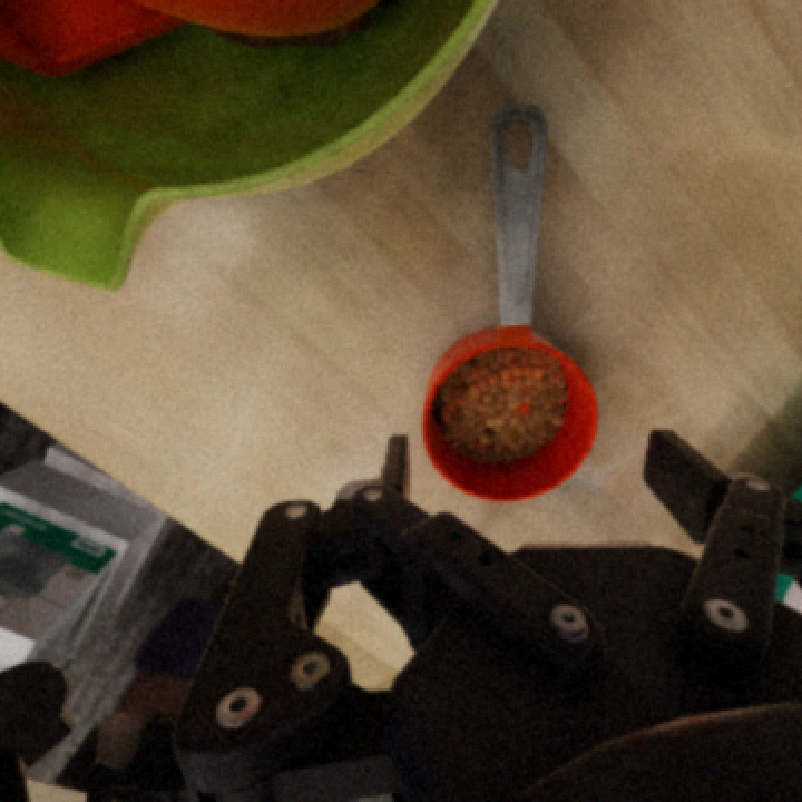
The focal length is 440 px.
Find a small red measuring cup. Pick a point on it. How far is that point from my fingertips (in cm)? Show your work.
Where the fingertips would meet: at (523, 441), depth: about 17.1 cm
Small red measuring cup: at (500, 428), depth: about 21.1 cm
Forward = object depth - fingertip depth = 21.1 - 17.1 = 4.0 cm
Right of the fingertips: about -0.3 cm
Down from the fingertips: about -0.2 cm
Distance = sqrt(forward^2 + right^2 + down^2) = sqrt(4.0^2 + (-0.3)^2 + (-0.2)^2) = 4.0 cm
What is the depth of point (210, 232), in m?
0.186
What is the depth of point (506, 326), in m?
0.166
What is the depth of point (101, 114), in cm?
14.0
